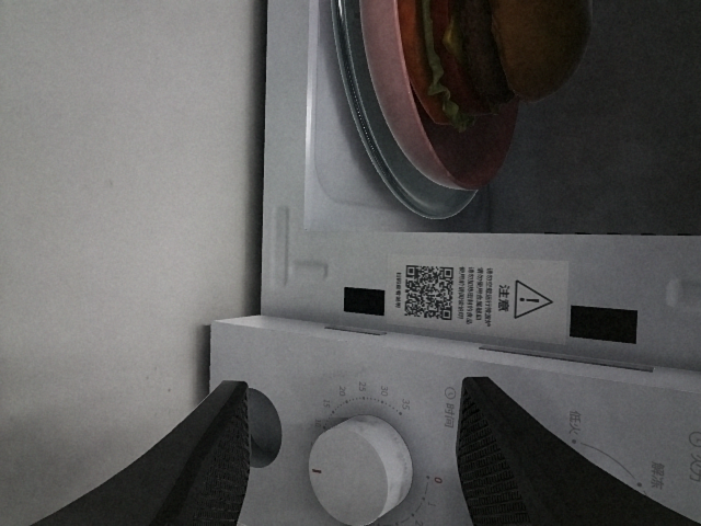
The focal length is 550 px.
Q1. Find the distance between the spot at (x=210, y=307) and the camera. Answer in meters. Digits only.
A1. 0.291

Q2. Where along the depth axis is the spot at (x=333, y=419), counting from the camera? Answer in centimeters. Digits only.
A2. 22.9

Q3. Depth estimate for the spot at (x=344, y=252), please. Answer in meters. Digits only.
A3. 0.266

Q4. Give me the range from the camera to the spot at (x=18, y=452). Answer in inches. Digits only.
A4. 8.4

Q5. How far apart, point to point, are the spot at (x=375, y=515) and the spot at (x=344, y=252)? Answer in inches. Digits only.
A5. 4.7

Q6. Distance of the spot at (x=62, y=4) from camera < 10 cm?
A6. No

